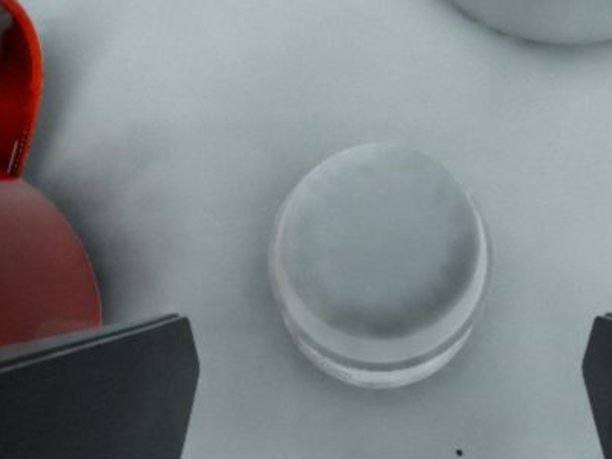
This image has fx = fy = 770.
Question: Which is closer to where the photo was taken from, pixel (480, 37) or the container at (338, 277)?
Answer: The container at (338, 277).

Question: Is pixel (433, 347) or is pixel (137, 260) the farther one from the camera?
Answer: Pixel (137, 260).

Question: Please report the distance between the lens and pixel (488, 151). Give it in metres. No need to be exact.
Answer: Around 0.18 m.

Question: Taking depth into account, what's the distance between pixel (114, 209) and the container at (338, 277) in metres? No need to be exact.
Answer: Around 0.10 m.

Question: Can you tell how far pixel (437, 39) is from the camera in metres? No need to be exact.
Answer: Around 0.18 m.

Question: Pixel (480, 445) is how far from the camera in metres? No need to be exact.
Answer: Around 0.17 m.

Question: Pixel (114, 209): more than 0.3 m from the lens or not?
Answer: No.

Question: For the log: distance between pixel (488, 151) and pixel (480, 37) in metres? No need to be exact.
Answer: Around 0.03 m.

